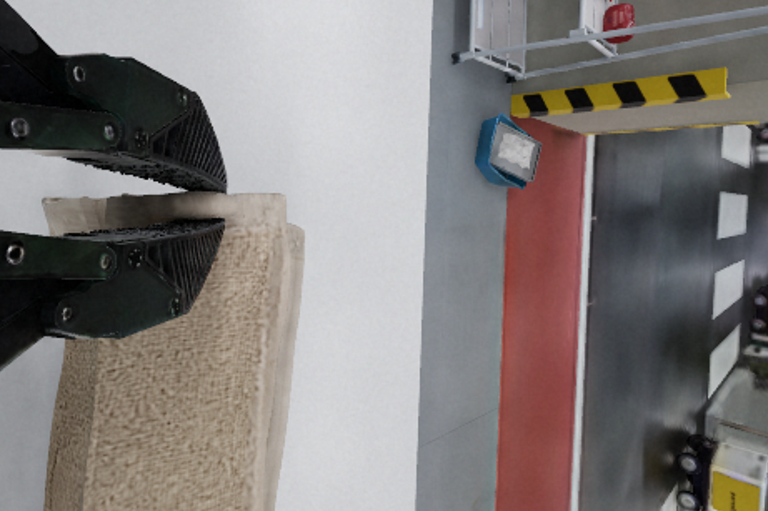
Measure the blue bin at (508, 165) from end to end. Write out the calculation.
True size ≈ 26.8 cm
Edge pixels: (500, 186), (514, 122)
Size in the image = √((514 - 500)² + (186 - 122)²) = 66 px
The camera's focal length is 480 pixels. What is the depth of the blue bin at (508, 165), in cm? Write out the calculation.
Depth = focal length · true size / size in the image = 480 · 26.8 / 66 = 194.9 cm
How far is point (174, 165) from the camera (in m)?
0.143
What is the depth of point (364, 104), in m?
0.412
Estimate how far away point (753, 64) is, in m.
1.491
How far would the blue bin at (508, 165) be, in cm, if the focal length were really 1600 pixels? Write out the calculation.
Depth = focal length · true size / size in the image = 1600 · 26.8 / 66 = 649.7 cm
